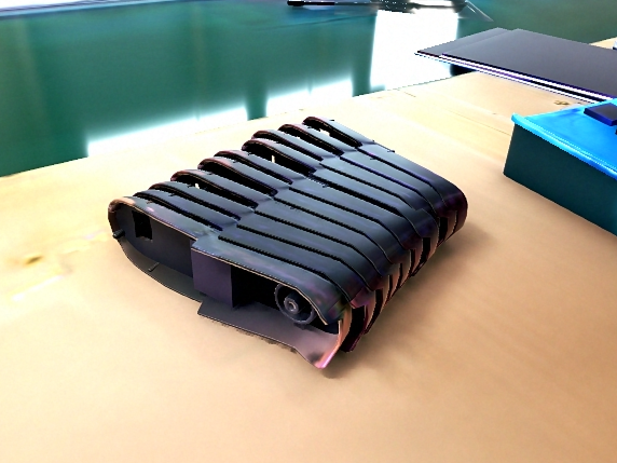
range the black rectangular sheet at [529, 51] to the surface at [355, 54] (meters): 0.146
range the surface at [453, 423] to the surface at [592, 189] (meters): 0.141
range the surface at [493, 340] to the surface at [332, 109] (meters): 0.211
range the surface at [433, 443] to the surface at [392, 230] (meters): 0.069
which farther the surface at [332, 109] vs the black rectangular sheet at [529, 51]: black rectangular sheet at [529, 51]
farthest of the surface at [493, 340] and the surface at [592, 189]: surface at [592, 189]
